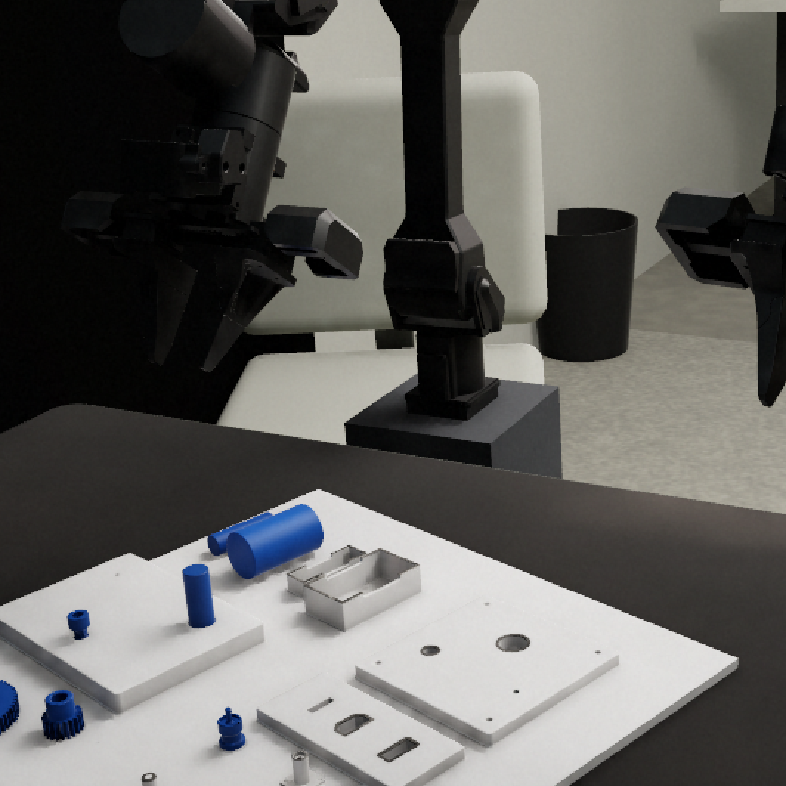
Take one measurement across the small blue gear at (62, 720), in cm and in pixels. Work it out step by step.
Physical size ≈ 2.6 cm
Edge pixels: (56, 691), (66, 738)
Size in the image = √((66 - 56)² + (738 - 691)²) = 48 px
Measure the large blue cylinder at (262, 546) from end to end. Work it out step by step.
Physical size ≈ 6.6 cm
Edge pixels: (229, 561), (320, 520)
Size in the image = √((320 - 229)² + (561 - 520)²) = 100 px
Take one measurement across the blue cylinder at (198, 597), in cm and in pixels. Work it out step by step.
Physical size ≈ 3.9 cm
Edge pixels: (194, 564), (202, 627)
Size in the image = √((202 - 194)² + (627 - 564)²) = 64 px
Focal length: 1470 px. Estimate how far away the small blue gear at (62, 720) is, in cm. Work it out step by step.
Distance = focal length × physical size / size in the image = 1470 × 2.6 / 48 = 79.6 cm
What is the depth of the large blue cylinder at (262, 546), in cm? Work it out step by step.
Distance = focal length × physical size / size in the image = 1470 × 6.6 / 100 = 97.0 cm
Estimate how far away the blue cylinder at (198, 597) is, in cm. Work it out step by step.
Distance = focal length × physical size / size in the image = 1470 × 3.9 / 64 = 89.6 cm
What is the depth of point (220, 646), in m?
0.878
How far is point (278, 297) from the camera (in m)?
2.472
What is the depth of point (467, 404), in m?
1.249
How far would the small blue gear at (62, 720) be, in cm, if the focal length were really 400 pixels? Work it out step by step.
Distance = focal length × physical size / size in the image = 400 × 2.6 / 48 = 21.7 cm
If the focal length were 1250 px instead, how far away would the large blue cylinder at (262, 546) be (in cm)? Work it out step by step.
Distance = focal length × physical size / size in the image = 1250 × 6.6 / 100 = 82.5 cm
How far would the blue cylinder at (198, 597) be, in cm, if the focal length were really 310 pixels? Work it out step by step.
Distance = focal length × physical size / size in the image = 310 × 3.9 / 64 = 18.9 cm
